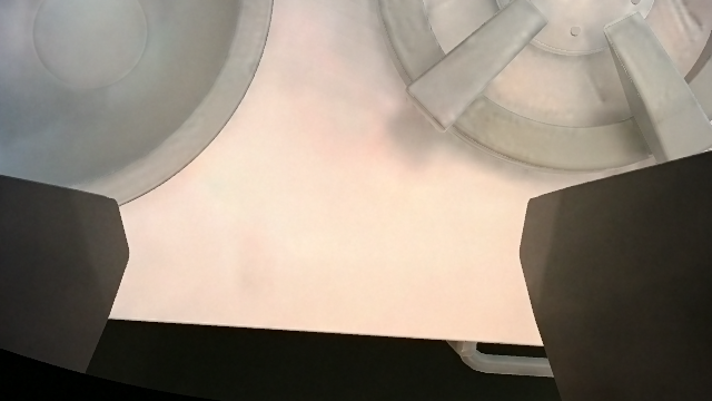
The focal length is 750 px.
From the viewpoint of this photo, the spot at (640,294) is 7.3 cm away.
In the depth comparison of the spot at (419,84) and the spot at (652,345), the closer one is the spot at (652,345).
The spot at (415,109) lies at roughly 25.3 cm from the camera.
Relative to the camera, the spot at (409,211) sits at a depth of 25.1 cm.
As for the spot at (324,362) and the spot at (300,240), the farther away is the spot at (324,362).
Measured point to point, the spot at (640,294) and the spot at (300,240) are 18.3 cm apart.
